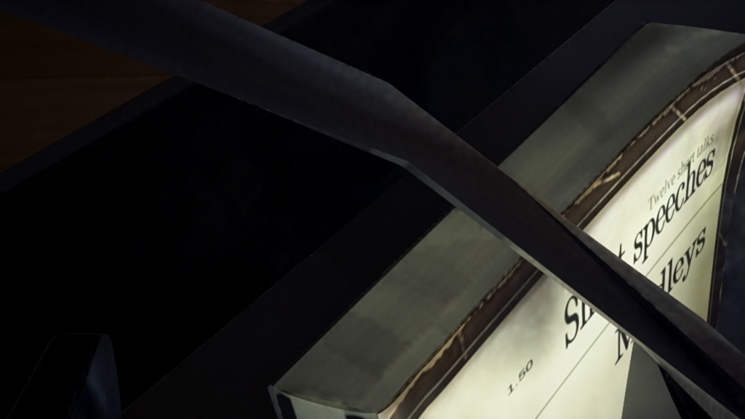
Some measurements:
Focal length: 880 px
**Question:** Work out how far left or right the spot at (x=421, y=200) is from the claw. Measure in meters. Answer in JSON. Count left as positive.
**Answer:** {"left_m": -0.010}

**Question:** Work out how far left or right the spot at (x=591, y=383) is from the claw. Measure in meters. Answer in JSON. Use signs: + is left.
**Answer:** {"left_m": -0.035}

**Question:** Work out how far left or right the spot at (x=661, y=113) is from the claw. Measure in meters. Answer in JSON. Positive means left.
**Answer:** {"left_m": -0.044}

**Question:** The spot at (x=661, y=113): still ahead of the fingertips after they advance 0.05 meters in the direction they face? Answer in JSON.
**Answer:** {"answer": false}

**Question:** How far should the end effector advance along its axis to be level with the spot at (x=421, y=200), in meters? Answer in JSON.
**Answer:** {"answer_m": 0.072}

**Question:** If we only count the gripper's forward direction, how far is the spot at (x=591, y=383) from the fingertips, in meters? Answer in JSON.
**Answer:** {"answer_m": 0.014}

